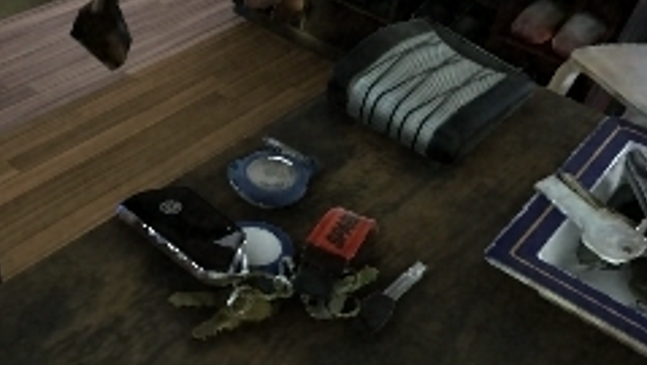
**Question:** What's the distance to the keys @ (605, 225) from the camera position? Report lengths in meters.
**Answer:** Depth: 0.359 m.

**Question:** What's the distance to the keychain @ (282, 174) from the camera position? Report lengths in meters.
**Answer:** Depth: 0.370 m.

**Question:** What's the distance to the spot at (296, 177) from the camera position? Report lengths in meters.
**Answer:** Depth: 0.372 m.

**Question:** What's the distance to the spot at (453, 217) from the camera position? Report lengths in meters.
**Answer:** Depth: 0.388 m.

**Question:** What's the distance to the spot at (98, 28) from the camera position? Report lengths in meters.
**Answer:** Depth: 0.645 m.

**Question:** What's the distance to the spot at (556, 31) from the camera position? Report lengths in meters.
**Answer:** Depth: 1.720 m.

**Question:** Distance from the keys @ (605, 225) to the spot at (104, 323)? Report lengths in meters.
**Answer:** Looks like 0.237 m.

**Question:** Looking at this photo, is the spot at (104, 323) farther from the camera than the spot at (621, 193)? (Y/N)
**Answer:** N.

